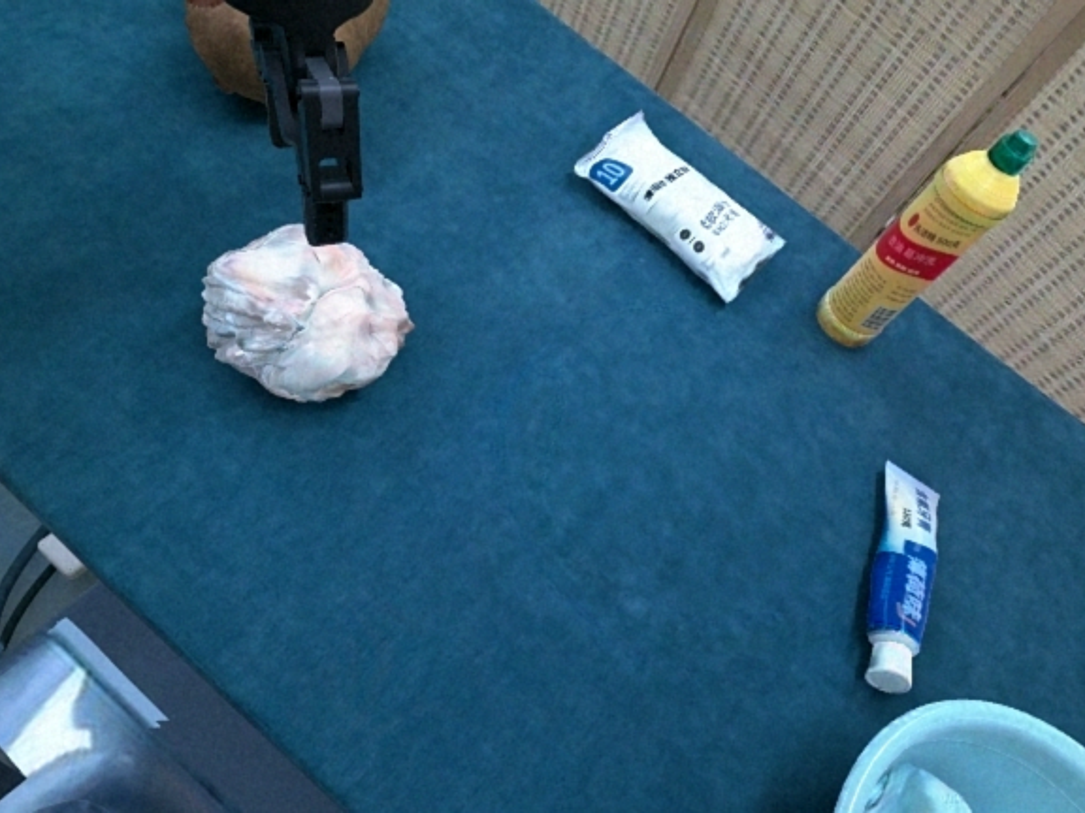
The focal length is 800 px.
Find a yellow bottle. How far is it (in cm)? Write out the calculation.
Position in the image: (846, 311)
Edge pixels: (829, 336), (996, 169)
Apparent size = √((996 − 829)² + (336 − 169)²) = 236 px
Physical size ≈ 20.1 cm
Depth = focal length × physical size ÷ apparent size = 800 × 20.1 ÷ 236 = 68.1 cm
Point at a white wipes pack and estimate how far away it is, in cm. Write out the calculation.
Position in the image: (633, 149)
Edge pixels: (604, 137), (755, 276)
Apparent size = √((755 − 604)² + (276 − 137)²) = 205 px
Physical size ≈ 19.5 cm
Depth = focal length × physical size ÷ apparent size = 800 × 19.5 ÷ 205 = 76.1 cm
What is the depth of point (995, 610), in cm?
65.3
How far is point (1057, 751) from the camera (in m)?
0.488
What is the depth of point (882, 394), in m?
0.745
